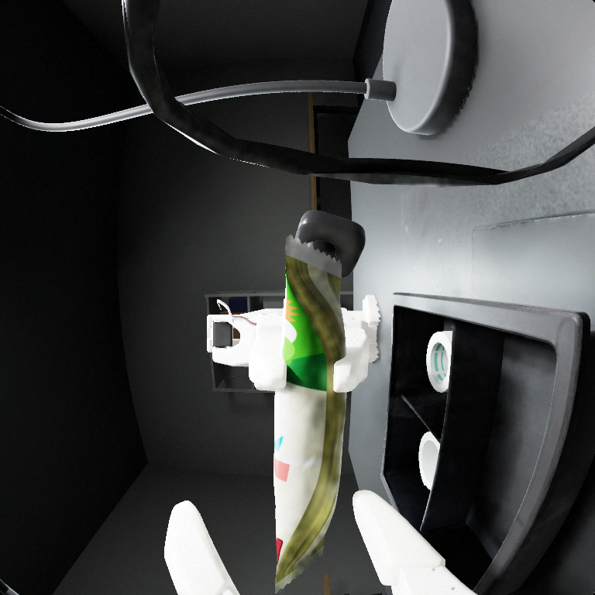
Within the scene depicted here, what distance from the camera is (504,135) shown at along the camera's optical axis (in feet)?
0.382

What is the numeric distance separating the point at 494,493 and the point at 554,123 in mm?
202

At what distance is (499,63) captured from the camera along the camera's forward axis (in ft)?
0.322

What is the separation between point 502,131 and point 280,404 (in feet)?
0.604

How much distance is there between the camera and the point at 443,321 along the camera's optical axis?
0.691ft

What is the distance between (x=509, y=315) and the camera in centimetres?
8.0

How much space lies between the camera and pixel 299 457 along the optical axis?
0.305ft

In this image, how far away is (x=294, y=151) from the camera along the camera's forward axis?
4.4cm

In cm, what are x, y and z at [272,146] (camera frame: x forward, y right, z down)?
(4.2, -0.4, -2.4)

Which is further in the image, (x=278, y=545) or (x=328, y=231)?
(x=328, y=231)

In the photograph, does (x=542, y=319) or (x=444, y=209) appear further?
(x=444, y=209)

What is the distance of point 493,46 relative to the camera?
0.096 metres

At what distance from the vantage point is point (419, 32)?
14.1 centimetres

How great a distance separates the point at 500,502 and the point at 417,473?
108mm

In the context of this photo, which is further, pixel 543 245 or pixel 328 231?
pixel 328 231

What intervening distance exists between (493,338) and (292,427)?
119 mm

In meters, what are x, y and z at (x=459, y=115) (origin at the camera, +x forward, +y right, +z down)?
(0.158, 0.117, -0.133)
